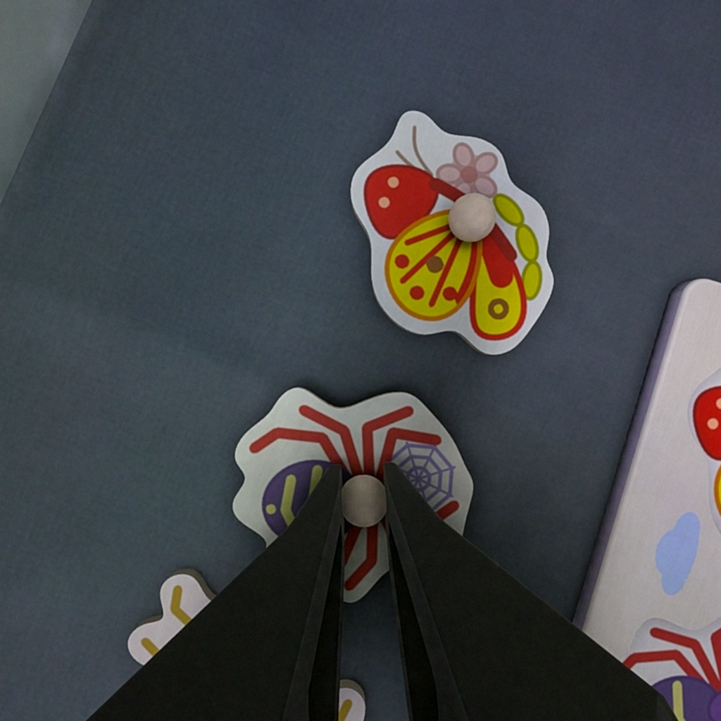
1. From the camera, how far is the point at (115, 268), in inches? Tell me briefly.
The point at (115, 268) sits about 5.0 inches away.
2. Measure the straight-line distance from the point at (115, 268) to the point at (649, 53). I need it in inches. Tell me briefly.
approx 6.8 inches
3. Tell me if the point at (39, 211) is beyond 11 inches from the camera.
No
